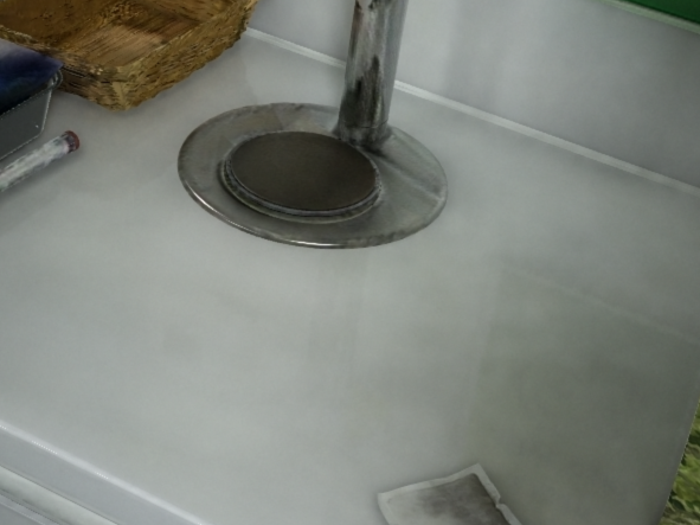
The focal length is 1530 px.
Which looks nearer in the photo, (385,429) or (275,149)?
(385,429)

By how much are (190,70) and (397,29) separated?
8.18 inches

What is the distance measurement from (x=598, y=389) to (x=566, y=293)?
11.3 cm

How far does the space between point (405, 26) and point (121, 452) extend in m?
0.563

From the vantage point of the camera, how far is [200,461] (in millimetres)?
950

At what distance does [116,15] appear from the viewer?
56.23 inches

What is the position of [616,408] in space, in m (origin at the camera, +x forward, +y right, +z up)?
(1.045, 0.182, -0.100)

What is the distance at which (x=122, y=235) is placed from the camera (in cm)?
114.3

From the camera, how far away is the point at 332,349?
106.0 centimetres

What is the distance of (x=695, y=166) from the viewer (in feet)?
4.233

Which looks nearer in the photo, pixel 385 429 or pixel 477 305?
pixel 385 429

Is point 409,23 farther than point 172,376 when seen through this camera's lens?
Yes

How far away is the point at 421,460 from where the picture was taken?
0.976 metres

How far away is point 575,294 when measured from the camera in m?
1.152

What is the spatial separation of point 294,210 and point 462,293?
14.8cm

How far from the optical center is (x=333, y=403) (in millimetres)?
1012

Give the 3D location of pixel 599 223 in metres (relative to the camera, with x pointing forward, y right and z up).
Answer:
(1.241, 0.203, 0.032)
